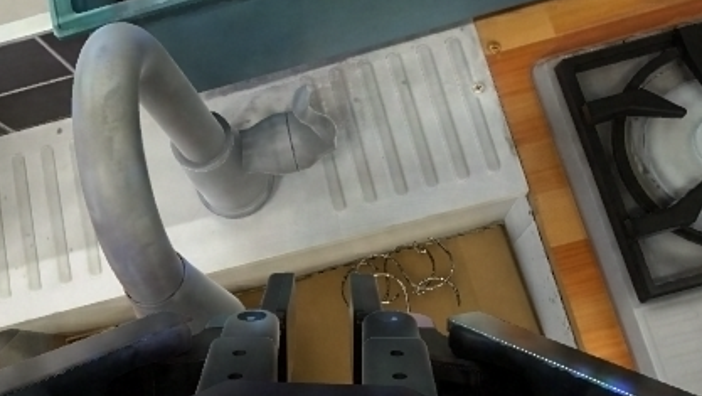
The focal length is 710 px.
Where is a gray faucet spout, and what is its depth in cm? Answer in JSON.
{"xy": [140, 61], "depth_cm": 22.3}
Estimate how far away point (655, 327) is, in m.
0.364
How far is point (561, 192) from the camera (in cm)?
40.1
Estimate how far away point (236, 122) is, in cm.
43.0
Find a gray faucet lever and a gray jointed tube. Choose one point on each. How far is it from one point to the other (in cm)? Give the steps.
Gray faucet lever: pixel (288, 133), depth ≈ 35.9 cm
Gray jointed tube: pixel (231, 201), depth ≈ 39.1 cm
Offset in the image plane ≈ 4.9 cm
Depth offset = 39.1 − 35.9 = 3.2 cm
Total distance = √(offset in the image plane² + depth offset²) = √(4.9² + 3.2²) = 5.9 cm
